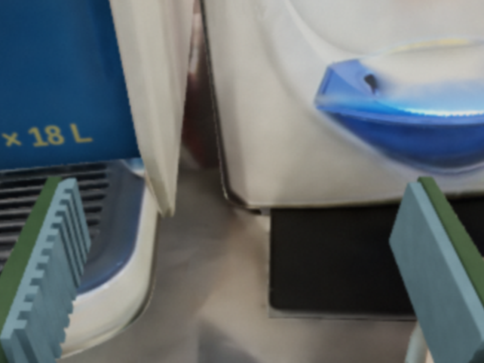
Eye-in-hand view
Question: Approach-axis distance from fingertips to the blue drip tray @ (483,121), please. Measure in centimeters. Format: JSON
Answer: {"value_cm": 13.8}

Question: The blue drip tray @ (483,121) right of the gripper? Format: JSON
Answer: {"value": true}

